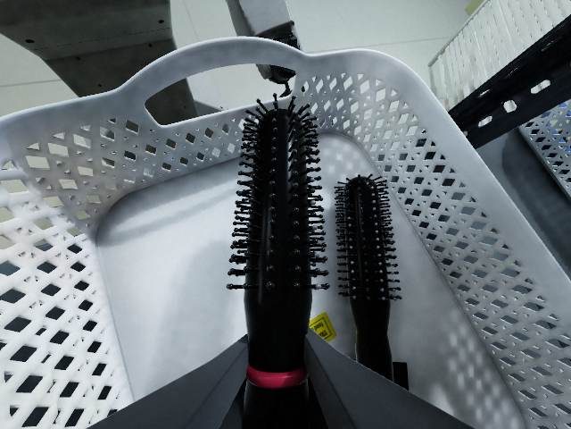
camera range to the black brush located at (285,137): 9.1 cm.
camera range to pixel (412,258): 17.5 cm.
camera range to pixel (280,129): 9.2 cm.
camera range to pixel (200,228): 15.0 cm.
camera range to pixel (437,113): 13.9 cm.
